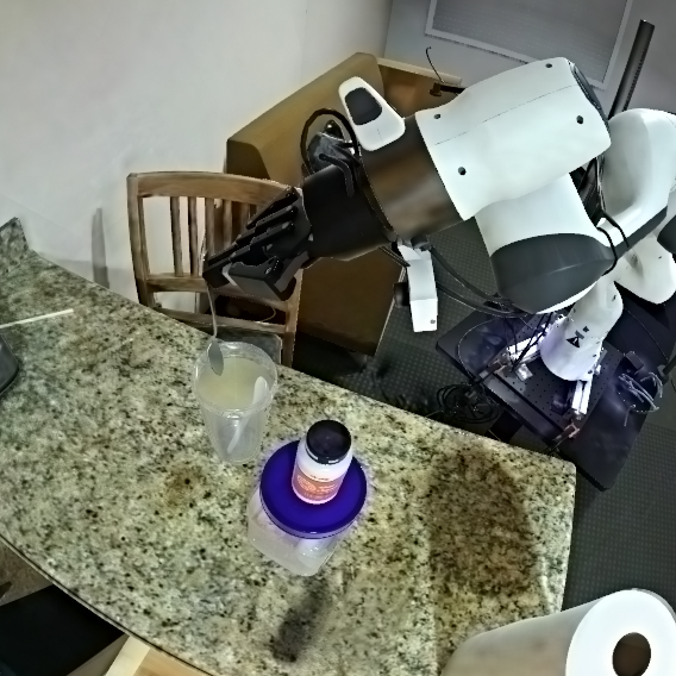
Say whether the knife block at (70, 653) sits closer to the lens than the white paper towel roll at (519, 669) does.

no

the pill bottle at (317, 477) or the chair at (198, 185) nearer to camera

Closer: the pill bottle

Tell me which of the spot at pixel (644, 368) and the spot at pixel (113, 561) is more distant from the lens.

The more distant is the spot at pixel (644, 368).

